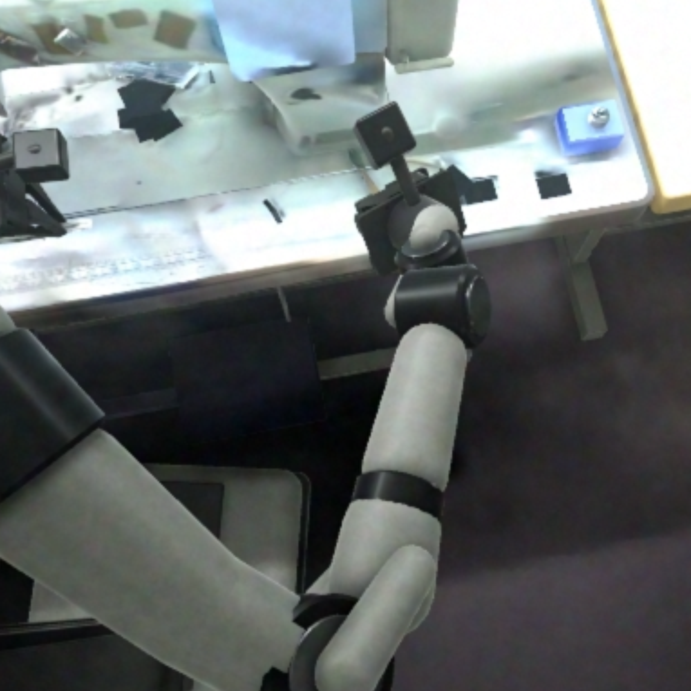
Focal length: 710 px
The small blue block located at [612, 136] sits 834 millimetres from the camera.
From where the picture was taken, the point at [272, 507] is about 1291 millimetres away.
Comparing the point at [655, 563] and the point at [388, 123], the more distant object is the point at [655, 563].
